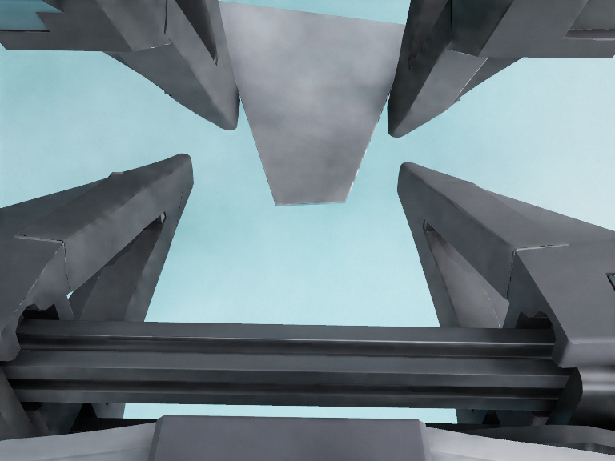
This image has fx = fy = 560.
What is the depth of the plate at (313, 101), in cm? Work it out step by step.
True size: about 6.2 cm
Edges: (287, 206), (312, 12)
Size in the image = sqrt((312 - 287)^2 + (206 - 12)^2) = 196 px
Depth = focal length * true size / size in the image = 560 * 6.2 / 196 = 17.7 cm
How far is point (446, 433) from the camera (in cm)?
6.5
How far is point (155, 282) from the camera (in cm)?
14.8
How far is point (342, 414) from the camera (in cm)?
23.1
